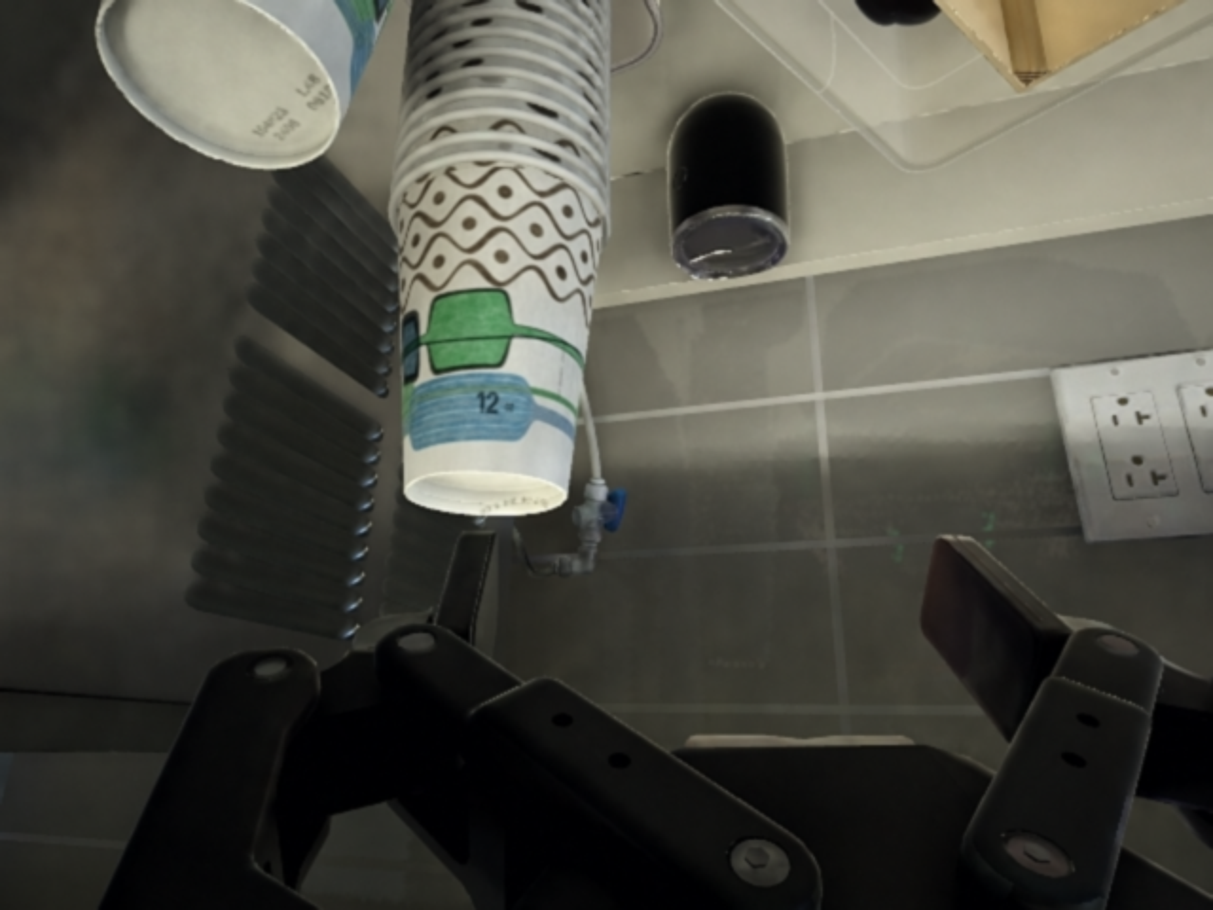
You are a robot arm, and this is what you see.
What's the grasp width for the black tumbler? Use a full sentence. In reality, the black tumbler is 8.3 cm wide.
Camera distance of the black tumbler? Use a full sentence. The depth of the black tumbler is 52.2 cm.
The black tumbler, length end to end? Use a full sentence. Physically, the black tumbler is about 12.6 cm in length.
